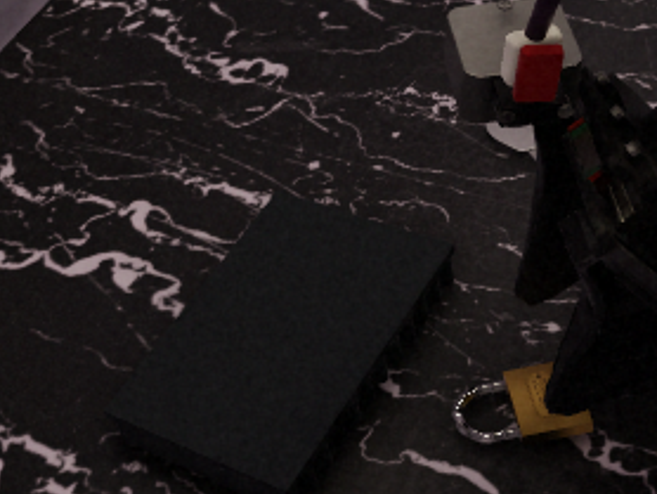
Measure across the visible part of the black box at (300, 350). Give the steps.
Real span ≈ 10.5 cm
Opposite edges: (203, 285), (373, 399)
Span in the image = √((373 - 203)² + (399 - 285)²) = 205 px
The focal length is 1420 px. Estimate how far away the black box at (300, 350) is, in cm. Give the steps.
Distance = focal length · real span / span in the image = 1420 · 10.5 / 205 = 72.7 cm
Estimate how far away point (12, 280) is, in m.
0.794
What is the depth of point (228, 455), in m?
0.643
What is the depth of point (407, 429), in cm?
65.6
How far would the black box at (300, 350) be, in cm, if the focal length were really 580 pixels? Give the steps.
Distance = focal length · real span / span in the image = 580 · 10.5 / 205 = 29.7 cm
